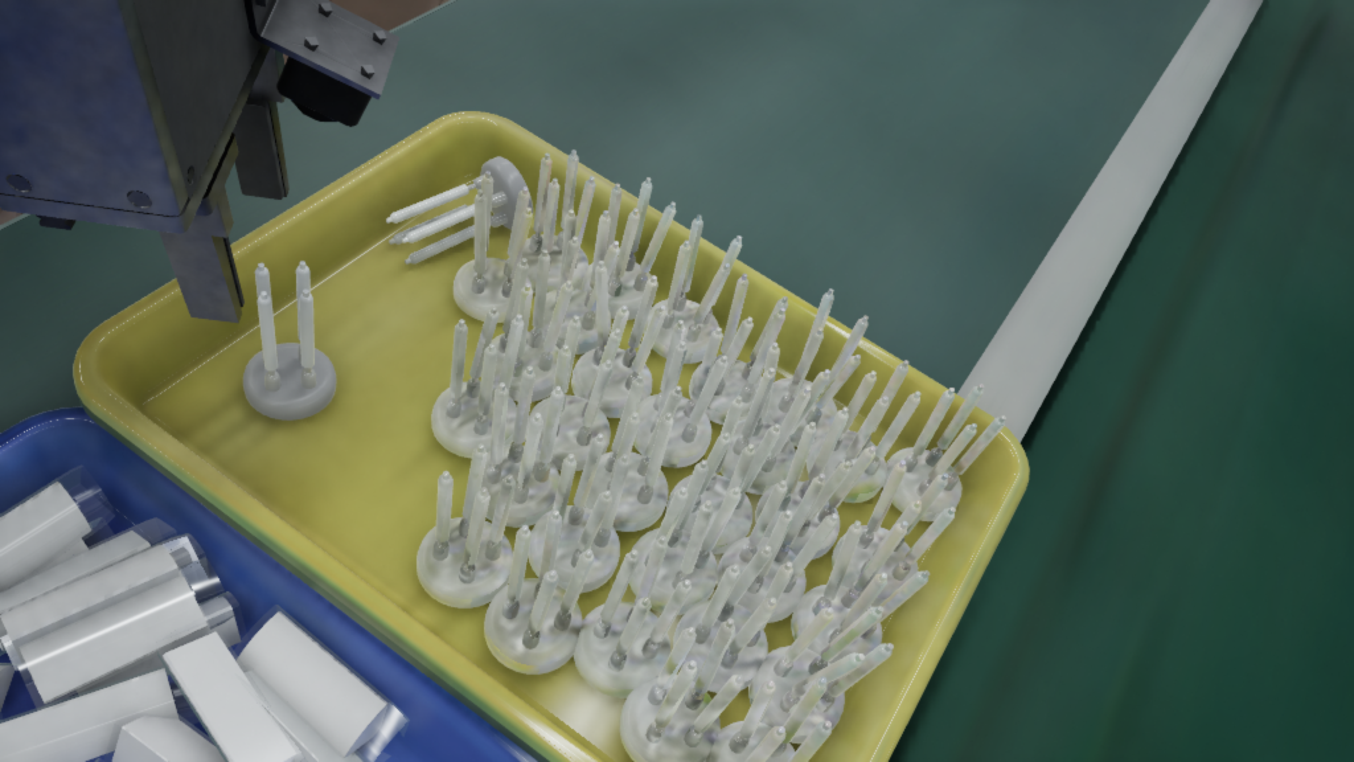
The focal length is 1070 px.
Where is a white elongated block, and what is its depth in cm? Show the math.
Position in the image: (56, 503)
Edge pixels: (23, 500), (59, 553)
Size in the image = sqrt((59 - 23)^2 + (553 - 500)^2) = 64 px
Physical size: about 2.3 cm
Distance = focal length * physical size / size in the image = 1070 * 2.3 / 64 = 38.5 cm
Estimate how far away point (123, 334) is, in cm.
41.7
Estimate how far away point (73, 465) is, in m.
0.410
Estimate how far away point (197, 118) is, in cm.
25.6
